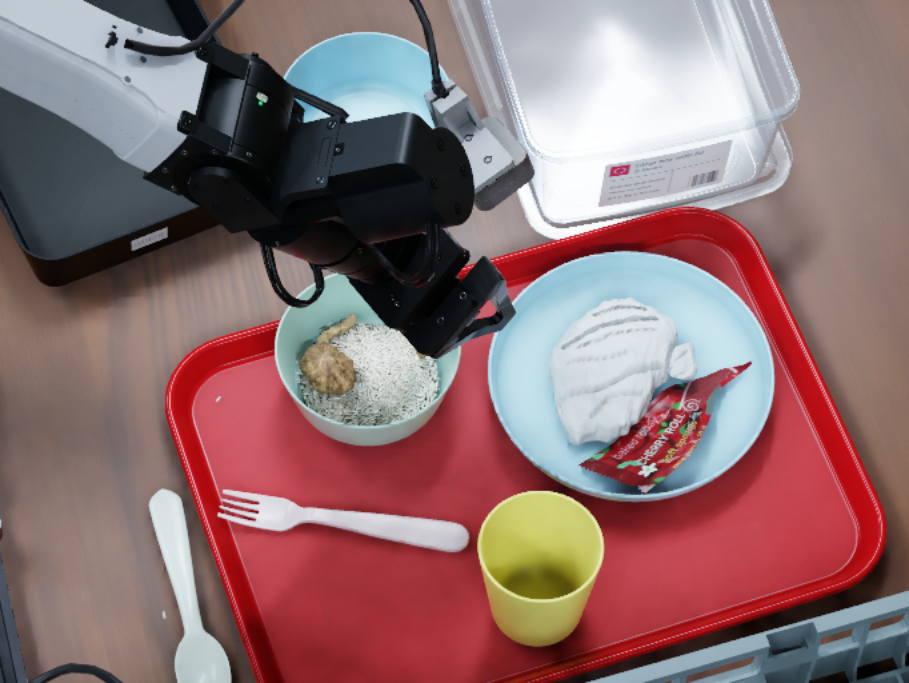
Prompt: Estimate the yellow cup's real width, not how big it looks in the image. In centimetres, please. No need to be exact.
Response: 7

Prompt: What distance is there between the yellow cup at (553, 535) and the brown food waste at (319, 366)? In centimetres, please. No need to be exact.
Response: 19

